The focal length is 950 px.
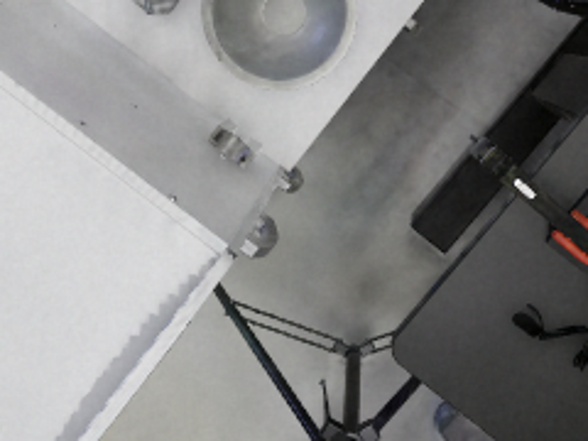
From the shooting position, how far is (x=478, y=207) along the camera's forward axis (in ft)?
4.677

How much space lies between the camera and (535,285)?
30.21 inches

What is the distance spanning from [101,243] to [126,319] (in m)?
0.056

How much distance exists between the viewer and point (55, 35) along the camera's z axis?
830 millimetres

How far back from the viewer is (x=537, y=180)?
2.460 ft

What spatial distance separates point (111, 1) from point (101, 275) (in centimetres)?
43.7

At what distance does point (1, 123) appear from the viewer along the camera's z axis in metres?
0.645

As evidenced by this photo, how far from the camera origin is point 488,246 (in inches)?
30.06

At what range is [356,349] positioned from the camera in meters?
1.447

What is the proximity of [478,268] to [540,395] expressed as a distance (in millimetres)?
119

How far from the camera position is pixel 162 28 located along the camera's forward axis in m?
1.001

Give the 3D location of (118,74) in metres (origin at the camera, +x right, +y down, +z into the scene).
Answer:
(-0.161, -0.135, 0.869)

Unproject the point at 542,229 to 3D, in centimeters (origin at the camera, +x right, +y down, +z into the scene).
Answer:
(19.9, 0.6, 75.8)
